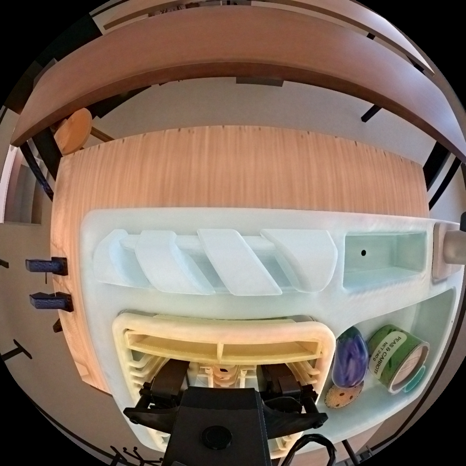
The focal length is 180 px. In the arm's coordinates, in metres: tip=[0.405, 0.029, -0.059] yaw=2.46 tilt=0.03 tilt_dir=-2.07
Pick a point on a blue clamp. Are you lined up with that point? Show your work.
Blue clamp: at (42, 302)
Spot straight below the gripper: (228, 342)
Error right in the image ≈ -0.253 m
Error up in the image ≈ 0.001 m
Image right, in the arm's axes = (cos(yaw), sin(yaw)) = (cos(2.46), sin(2.46)) = (-0.777, 0.630)
Image up, in the arm's axes = (-sin(yaw), cos(yaw)) = (-0.630, -0.777)
Move = error right × image right + error up × image up = -0.253 × (-0.777, 0.630) + 0.001 × (-0.630, -0.777) = (0.196, -0.160) m
New position = tip + move = (0.405, 0.029) + (0.196, -0.160) = (0.601, -0.131) m
Length of the move = √(0.196² + (-0.160)²) = 0.253 m
Lined up (within 0.02 m)? 0.253 ≥ 0.02, so no
